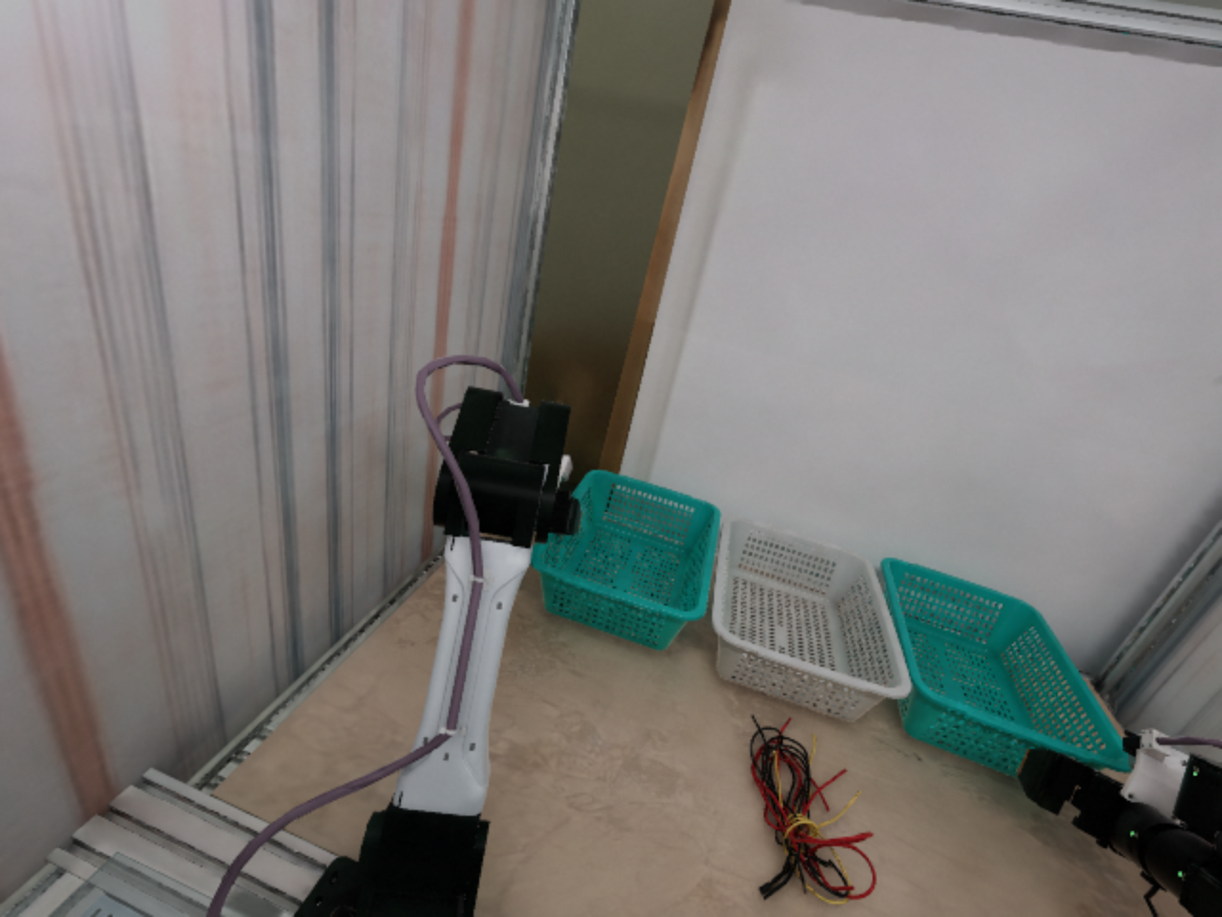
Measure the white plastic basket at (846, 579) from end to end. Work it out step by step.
Actual size ≈ 27.0 cm
Opposite edges: (713, 590), (903, 653)
Size in the image = √((903 - 713)² + (653 - 590)²) = 200 px
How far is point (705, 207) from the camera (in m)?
0.967
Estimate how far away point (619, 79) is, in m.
2.088
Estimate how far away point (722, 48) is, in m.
0.877
